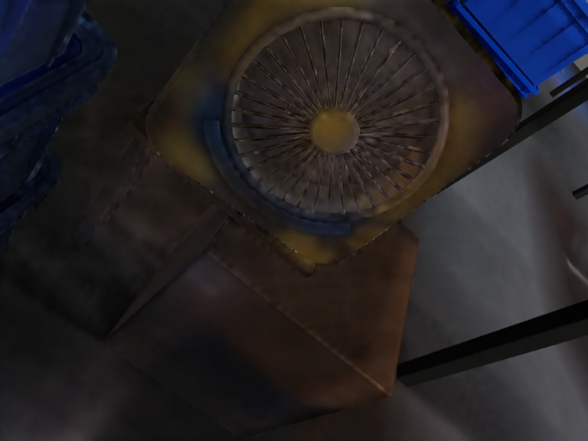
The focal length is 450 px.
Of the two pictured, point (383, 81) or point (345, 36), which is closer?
point (383, 81)

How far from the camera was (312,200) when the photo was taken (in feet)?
1.554

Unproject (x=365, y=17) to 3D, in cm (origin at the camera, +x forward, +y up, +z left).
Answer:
(33.3, 14.9, -5.3)

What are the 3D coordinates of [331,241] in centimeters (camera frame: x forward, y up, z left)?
(47.7, -2.2, -3.9)

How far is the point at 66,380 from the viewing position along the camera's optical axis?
0.621 meters

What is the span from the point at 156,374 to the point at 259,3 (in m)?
0.552

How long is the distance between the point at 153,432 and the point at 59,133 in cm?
52.4

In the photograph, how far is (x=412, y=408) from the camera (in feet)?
3.294

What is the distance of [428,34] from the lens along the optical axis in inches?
13.51

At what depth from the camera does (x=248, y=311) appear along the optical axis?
499mm

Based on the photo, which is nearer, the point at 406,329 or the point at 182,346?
the point at 182,346

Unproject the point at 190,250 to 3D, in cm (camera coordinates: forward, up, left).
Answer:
(56.8, -3.8, 13.0)

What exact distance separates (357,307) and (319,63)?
29.1cm

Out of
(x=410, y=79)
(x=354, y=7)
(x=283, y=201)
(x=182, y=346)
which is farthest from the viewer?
(x=182, y=346)

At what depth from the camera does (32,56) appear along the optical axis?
33.3cm

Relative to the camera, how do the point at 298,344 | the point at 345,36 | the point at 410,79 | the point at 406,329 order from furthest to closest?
the point at 406,329
the point at 298,344
the point at 345,36
the point at 410,79

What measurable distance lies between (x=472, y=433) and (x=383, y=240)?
0.716 meters

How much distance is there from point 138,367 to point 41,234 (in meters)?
0.252

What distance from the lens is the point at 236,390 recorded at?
0.629 m

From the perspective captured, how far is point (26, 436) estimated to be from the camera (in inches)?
22.28

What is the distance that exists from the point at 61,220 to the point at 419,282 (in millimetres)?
910

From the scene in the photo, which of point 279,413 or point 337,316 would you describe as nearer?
point 337,316

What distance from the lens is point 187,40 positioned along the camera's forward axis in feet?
3.733
